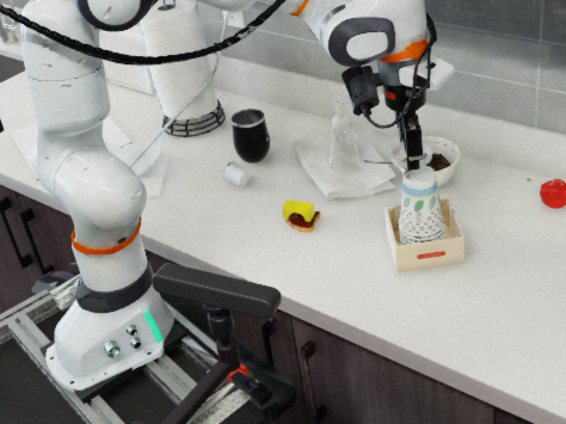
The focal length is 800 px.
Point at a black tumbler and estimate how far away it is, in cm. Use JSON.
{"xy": [257, 149], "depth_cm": 187.8}
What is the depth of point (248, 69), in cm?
216.3
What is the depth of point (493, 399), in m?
1.283
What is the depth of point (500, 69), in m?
1.699
